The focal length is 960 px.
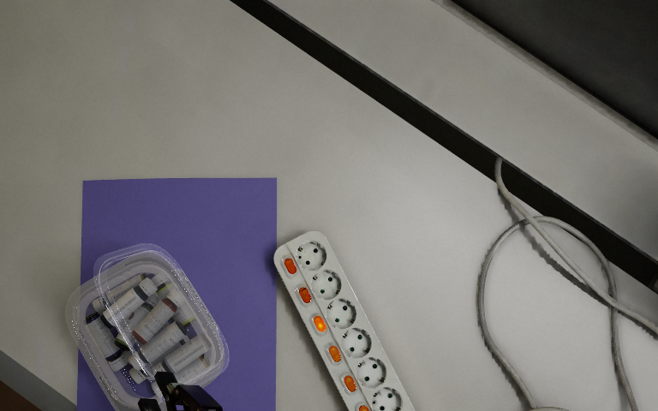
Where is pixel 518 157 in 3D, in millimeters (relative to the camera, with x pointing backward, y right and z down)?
(-1299, 256, -65)

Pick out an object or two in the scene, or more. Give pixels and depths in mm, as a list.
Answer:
- tangled cables [547, 238]: 1238 mm
- white power strip [356, 339]: 1246 mm

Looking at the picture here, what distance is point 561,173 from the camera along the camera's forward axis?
4.251 ft

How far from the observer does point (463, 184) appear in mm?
1296

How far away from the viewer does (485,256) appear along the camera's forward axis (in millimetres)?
1283

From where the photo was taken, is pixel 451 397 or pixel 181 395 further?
pixel 451 397

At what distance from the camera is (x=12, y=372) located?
1.268 metres

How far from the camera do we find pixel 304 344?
4.158 ft

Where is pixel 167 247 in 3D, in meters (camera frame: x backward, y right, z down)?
(-1.283, -0.215, 0.057)

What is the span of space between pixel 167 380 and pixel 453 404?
39.8cm

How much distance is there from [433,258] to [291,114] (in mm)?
273

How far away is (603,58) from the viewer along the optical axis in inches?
47.28

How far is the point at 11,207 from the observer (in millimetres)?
1292

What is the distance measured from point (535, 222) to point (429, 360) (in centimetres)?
22.8

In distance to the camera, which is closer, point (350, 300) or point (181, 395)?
point (181, 395)

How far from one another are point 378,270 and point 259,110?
0.270m

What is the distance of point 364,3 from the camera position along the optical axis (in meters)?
1.327
